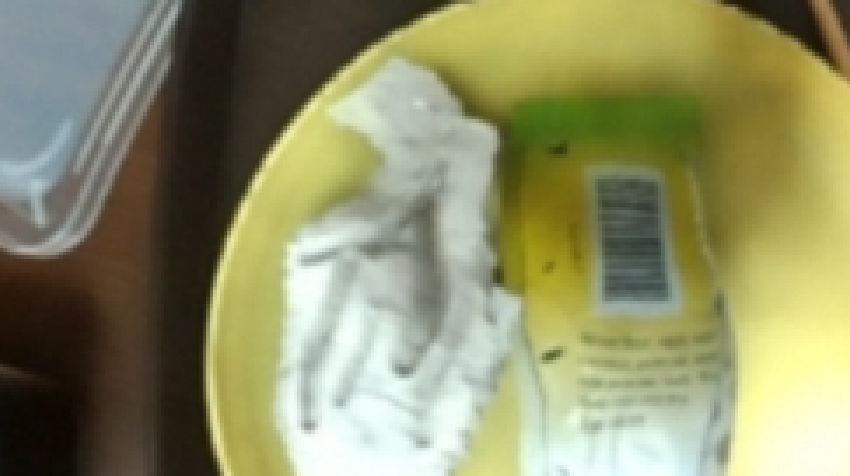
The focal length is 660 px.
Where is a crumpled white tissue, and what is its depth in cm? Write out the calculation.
Pixel: (362, 295)
Edge pixels: (283, 265), (510, 325)
Span in pixels = √((510 - 283)² + (325 - 265)²) = 235 px
Physical span ≈ 5.4 cm
Distance = focal length · physical span / span in pixels = 660 · 5.4 / 235 = 15.2 cm
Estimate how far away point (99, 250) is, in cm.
17.0
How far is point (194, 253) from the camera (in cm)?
15.9
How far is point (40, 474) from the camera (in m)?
0.135
